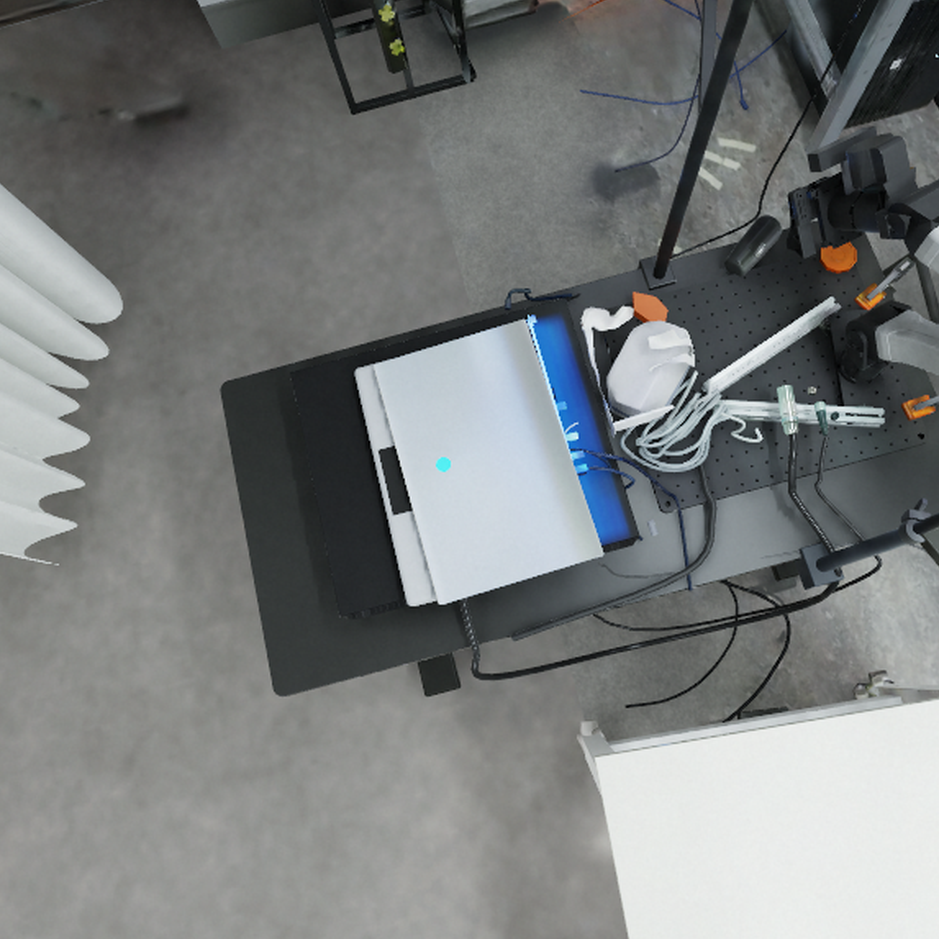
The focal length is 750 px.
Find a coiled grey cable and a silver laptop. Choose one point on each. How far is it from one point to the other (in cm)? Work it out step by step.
Coiled grey cable: at (705, 440), depth ~ 123.7 cm
Silver laptop: at (513, 466), depth ~ 114.2 cm
Offset across the image ~ 32.3 cm
Depth offset = 123.7 - 114.2 = 9.5 cm
Straight-line distance = sqrt(offset across the image**2 + depth offset**2) = sqrt(32.3**2 + 9.5**2) = 33.7 cm
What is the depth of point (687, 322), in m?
1.31
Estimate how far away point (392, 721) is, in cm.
191.6
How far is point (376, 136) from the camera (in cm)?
233.4
